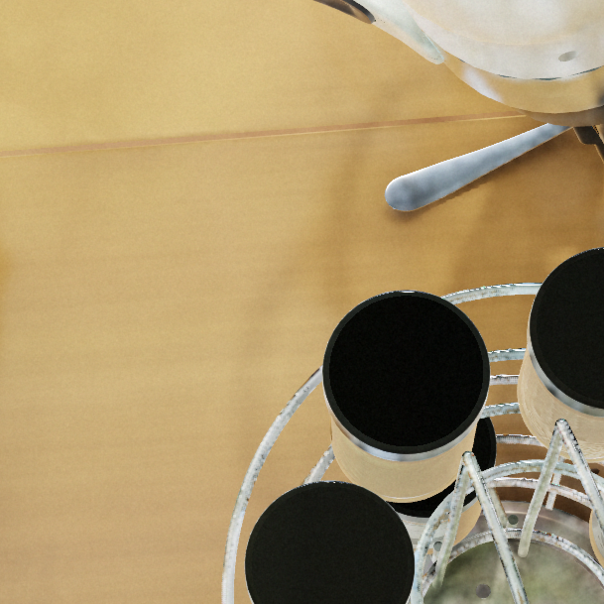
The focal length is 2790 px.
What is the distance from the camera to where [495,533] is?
0.708m

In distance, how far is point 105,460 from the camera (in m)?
0.980

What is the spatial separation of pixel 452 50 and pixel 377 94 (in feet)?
0.796

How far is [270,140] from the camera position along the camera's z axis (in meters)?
1.005

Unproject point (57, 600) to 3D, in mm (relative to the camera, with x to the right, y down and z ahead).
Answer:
(-85, 104, 969)

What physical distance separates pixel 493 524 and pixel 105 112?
1.139ft

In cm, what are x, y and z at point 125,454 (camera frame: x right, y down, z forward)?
(-6.2, 5.4, 98.0)

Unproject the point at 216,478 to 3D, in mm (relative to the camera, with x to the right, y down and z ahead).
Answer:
(-30, 62, 977)

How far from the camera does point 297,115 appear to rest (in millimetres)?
1007

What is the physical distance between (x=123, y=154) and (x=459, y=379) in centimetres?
29.2

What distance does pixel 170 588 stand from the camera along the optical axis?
0.969 meters

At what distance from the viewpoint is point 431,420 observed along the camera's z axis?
74.2cm

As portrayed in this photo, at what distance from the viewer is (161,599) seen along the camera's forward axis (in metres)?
0.968

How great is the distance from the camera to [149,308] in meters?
0.992

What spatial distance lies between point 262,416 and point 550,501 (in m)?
0.106

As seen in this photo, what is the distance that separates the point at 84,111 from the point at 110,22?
0.035 meters

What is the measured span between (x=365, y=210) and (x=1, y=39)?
148mm

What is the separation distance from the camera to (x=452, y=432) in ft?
2.431
